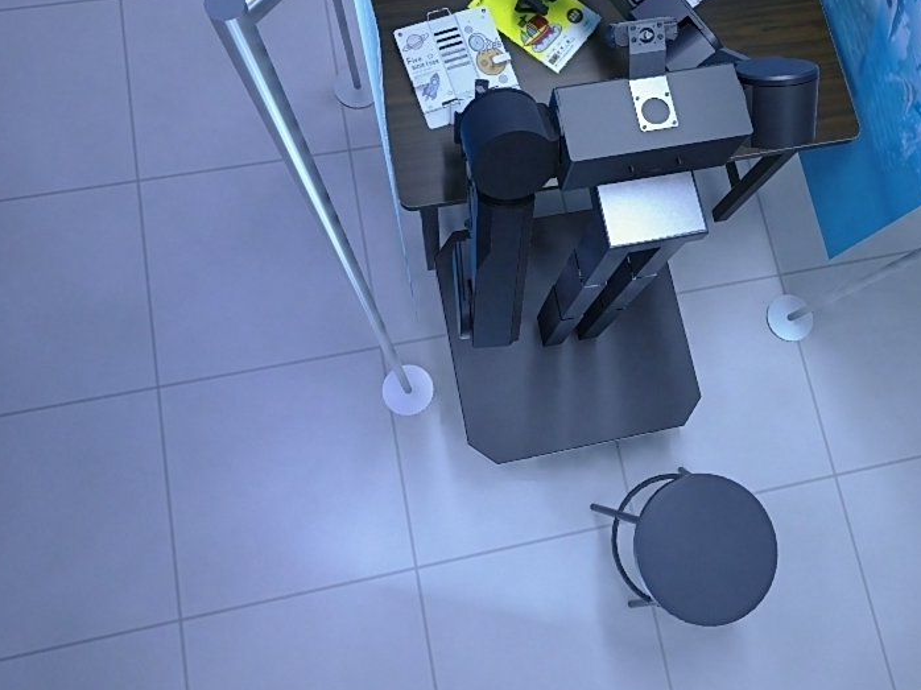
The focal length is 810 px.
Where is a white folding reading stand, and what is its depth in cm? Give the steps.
Location: (445, 82)
Edge pixels: (410, 80), (502, 43)
Size in the image = sqrt((502 - 410)**2 + (80 - 43)**2) = 99 px
Actual size ~ 21.0 cm
Depth = focal length * actual size / size in the image = 810 * 21.0 / 99 = 171.8 cm
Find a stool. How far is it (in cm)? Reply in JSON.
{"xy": [714, 529], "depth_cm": 178.5}
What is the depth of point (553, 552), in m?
2.186
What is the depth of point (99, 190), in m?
2.301
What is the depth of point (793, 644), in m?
2.190
